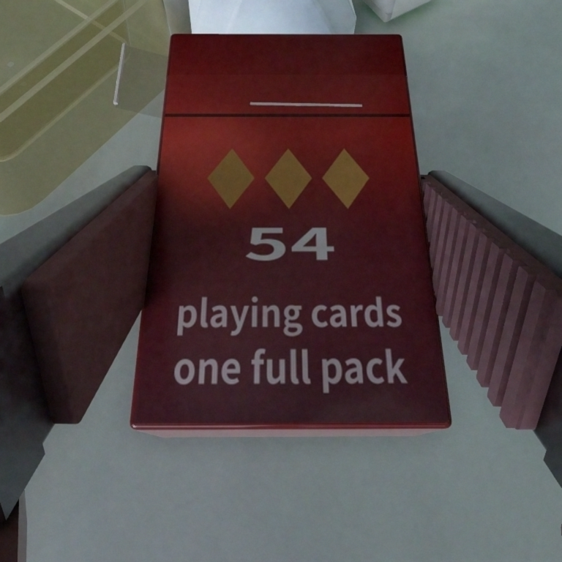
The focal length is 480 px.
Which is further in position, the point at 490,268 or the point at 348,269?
the point at 348,269

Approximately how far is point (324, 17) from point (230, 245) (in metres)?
0.112

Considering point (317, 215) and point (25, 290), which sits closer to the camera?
point (25, 290)

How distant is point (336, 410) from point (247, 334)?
0.020 m

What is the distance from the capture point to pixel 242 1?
0.156 meters

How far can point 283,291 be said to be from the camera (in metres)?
0.088

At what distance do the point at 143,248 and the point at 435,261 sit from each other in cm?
5.4

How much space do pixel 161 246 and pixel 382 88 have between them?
2.32 inches

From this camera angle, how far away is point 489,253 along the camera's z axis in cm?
6.7

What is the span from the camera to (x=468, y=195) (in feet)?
0.274

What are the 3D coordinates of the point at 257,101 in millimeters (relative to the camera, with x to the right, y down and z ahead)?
(-5, -39, 103)

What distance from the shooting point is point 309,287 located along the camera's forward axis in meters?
0.088

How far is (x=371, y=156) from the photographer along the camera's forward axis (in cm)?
9.8

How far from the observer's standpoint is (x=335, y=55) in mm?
108

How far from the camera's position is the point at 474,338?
70mm

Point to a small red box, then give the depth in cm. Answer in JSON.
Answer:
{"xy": [322, 307], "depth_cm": 8.7}

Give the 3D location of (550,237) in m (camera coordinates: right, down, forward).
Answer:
(0.036, -0.006, 0.064)
